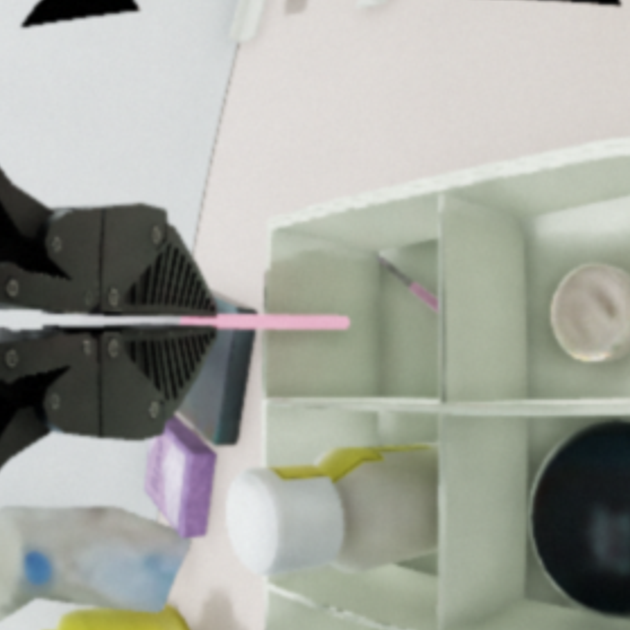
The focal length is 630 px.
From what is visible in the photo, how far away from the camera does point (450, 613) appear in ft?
0.611

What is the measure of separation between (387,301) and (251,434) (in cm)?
14.3

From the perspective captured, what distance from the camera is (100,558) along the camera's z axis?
1.365 ft

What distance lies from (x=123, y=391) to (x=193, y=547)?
0.331 m

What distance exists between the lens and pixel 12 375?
106 mm

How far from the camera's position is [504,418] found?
0.209 metres

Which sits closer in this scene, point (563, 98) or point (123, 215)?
point (123, 215)

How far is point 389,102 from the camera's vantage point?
299mm

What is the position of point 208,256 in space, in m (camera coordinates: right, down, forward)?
(-0.076, -0.041, 0.447)

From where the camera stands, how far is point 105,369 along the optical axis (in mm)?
141

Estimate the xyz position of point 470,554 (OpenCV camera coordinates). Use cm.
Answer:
(4.9, 8.0, 19.4)

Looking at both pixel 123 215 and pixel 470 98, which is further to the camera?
pixel 470 98

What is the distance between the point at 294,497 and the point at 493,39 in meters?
0.202

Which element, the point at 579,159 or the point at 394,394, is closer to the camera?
the point at 579,159

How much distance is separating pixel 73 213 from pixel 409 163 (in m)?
0.190

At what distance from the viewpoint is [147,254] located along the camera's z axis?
16.2cm

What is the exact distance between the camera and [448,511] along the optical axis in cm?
18.9

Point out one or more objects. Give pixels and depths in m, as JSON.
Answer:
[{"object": "grey pouch", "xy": [84, 545], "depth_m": 0.414}, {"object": "purple small box", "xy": [181, 452], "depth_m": 0.413}, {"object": "small bottle", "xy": [389, 518], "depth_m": 0.200}, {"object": "small round cap", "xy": [613, 308], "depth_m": 0.180}]
